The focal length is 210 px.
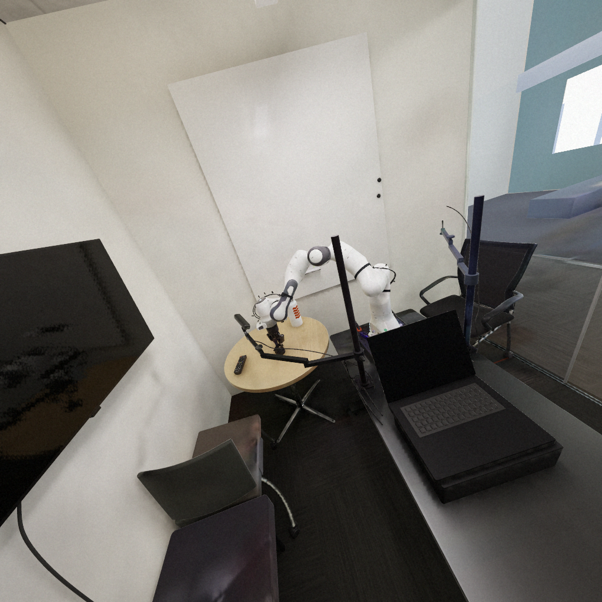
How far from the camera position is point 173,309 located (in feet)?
5.318

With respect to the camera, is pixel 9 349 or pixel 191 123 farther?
pixel 191 123

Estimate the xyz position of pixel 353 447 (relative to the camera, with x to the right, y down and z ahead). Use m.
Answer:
(0.354, 0.997, 1.429)

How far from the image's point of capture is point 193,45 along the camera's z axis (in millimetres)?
1157

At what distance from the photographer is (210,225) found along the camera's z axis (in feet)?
4.946

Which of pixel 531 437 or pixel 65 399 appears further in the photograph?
pixel 65 399

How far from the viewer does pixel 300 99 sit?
1.314 m

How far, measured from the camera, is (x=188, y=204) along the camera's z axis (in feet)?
4.701

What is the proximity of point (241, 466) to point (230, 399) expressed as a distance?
126.5cm

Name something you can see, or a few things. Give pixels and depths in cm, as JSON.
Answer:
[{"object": "laptop computer", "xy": [421, 354], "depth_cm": 78.3}]

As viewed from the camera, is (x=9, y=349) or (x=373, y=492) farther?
(x=373, y=492)

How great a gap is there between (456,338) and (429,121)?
167.2cm

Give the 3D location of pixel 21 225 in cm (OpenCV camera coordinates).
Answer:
(-104.8, -28.3, 78.8)

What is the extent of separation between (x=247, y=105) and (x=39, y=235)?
4.099 ft

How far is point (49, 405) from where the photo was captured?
60.9 cm

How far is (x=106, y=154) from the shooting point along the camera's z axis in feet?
4.117

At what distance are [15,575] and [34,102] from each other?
5.961 ft

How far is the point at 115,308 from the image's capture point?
94.3 centimetres
